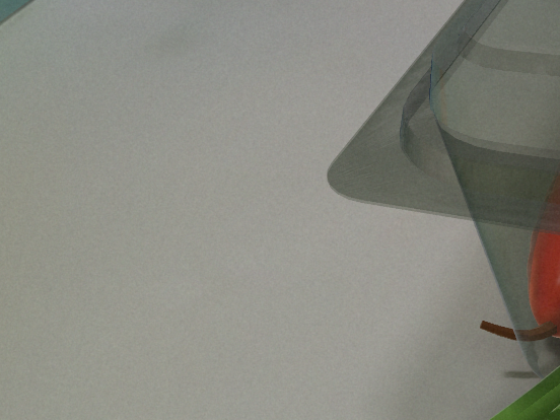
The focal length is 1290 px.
Can you tell how far the spot at (544, 416) is from the camera, in cm? Number only. 21.6
Can you tell how far the spot at (509, 335) is from the camera, in cm? Number only. 25.8
Can you tell how far the spot at (558, 407) is from the camera, in cm? Number only. 20.4
Can you tell how far the spot at (553, 412) is from the camera, in cm? Number only. 20.4
Can you tell how far the spot at (530, 409) is from the camera, in cm? Number only. 21.5
